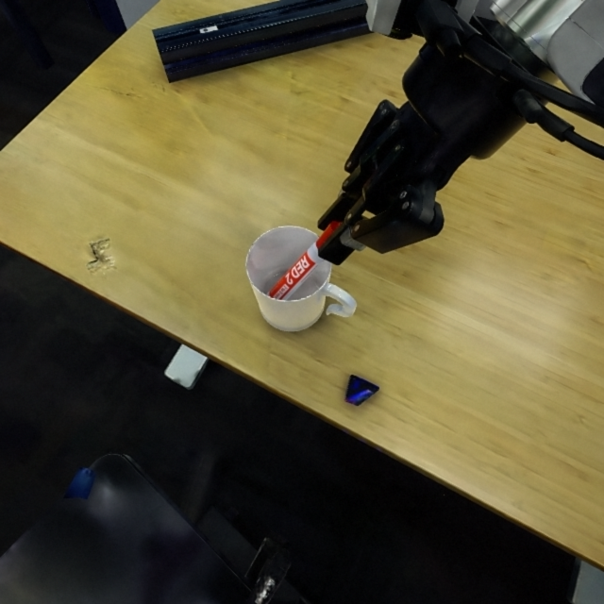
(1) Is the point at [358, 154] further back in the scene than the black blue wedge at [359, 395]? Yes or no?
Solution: No.
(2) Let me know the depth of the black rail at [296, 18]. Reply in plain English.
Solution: Maybe 54.5 cm.
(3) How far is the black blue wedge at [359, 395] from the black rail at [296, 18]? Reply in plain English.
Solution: About 47.5 cm.
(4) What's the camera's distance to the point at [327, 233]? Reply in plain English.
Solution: I'd say 33.8 cm.
